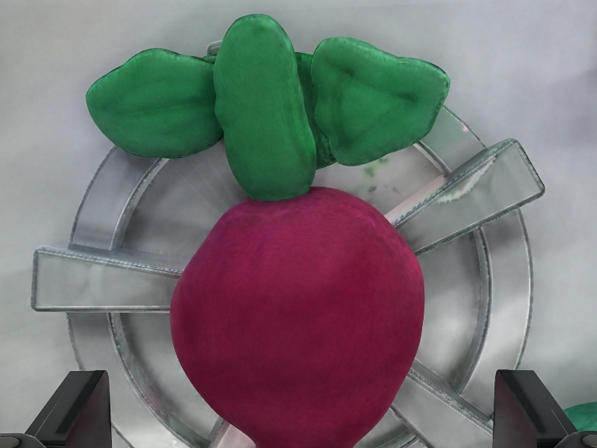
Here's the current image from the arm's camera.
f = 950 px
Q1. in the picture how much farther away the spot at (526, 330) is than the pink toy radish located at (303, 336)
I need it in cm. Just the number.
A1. 5.9

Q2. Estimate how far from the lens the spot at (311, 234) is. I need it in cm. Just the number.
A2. 21.2

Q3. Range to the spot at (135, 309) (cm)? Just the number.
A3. 25.0

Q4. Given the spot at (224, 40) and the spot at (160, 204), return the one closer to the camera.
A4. spot at (224, 40)

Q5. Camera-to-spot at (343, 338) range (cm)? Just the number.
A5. 20.7

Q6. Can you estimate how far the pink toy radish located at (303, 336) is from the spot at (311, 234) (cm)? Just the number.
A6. 2.3

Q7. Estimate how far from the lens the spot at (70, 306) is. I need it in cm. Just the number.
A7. 25.0

